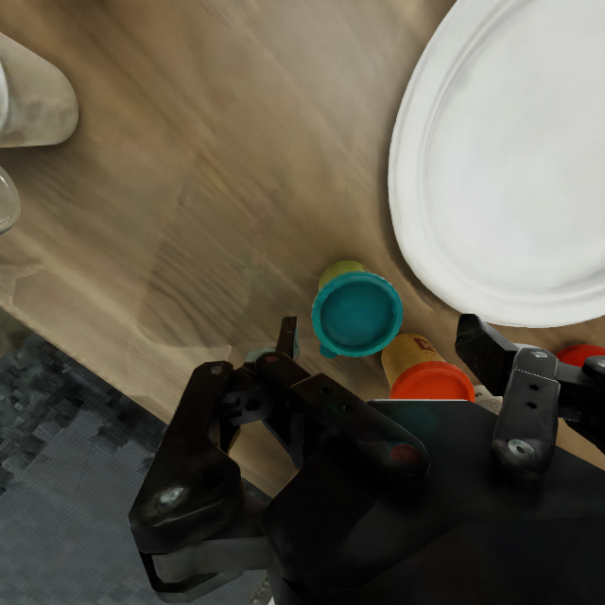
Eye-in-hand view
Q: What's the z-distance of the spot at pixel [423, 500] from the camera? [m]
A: I'd estimate 0.066 m.
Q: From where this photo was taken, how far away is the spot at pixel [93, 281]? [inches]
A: It's roughly 9.1 in from the lens.
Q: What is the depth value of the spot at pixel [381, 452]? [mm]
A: Close to 71 mm.
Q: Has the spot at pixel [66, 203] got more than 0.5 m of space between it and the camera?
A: nope
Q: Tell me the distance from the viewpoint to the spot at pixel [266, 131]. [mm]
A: It's 196 mm away.
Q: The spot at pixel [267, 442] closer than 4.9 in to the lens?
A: nope
